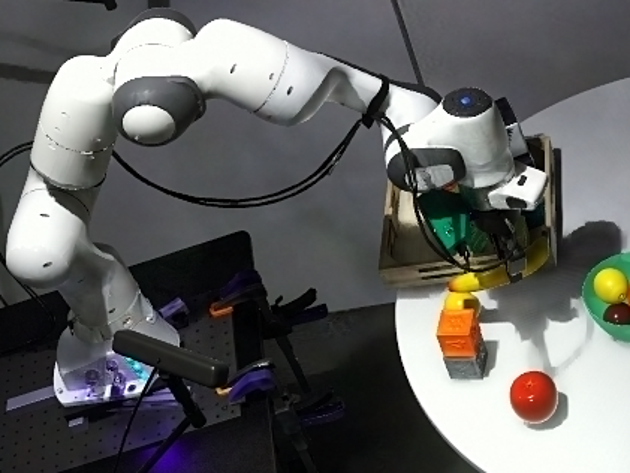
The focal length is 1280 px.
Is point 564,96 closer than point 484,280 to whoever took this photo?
No

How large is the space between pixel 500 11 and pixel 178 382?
51.12 inches

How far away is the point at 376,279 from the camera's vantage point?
10.458 ft

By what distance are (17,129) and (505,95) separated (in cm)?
110.7

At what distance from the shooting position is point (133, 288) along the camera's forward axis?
2.069 m

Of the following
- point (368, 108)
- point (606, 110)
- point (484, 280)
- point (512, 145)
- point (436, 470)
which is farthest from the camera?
point (436, 470)

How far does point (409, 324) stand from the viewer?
2.178 meters

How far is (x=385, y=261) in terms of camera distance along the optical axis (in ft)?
7.295

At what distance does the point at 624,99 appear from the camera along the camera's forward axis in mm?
2404

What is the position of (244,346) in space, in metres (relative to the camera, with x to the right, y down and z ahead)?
(-0.119, 0.187, 2.190)

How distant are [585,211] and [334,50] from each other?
721mm

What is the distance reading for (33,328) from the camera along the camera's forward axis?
2395mm

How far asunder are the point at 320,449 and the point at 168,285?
81.6 cm

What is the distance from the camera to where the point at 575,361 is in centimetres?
201.4

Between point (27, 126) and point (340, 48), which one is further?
point (27, 126)

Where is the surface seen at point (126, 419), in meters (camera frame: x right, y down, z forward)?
(-0.311, 0.303, 2.138)

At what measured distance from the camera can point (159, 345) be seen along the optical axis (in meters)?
1.564
